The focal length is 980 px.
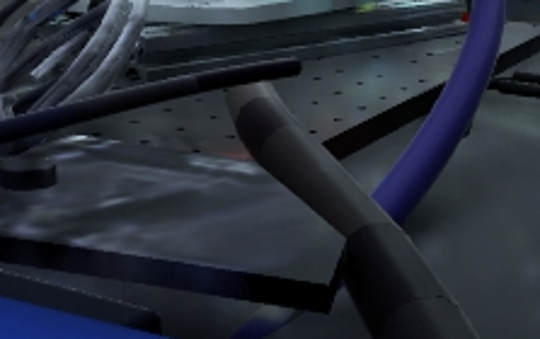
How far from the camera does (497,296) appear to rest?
292mm

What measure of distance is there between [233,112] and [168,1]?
24.0cm

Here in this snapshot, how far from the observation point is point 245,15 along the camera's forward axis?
1.734 ft

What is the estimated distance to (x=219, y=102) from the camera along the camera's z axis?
48.1cm

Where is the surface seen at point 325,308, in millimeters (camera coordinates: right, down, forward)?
(10, 26, 181)

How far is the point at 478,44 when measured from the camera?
41.0cm

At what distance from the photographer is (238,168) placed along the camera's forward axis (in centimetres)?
25.8

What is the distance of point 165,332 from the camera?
0.271 m

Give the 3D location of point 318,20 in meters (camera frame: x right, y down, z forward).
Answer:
(0.029, -0.088, 0.586)

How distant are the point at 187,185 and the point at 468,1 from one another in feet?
1.112

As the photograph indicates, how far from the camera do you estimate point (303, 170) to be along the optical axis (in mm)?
250

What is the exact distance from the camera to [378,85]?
52.0 cm

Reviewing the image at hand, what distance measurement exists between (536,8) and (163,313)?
0.627m

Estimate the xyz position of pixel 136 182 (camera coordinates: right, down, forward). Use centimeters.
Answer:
(-3.3, 0.3, 24.4)

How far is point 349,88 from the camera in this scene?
1.687ft
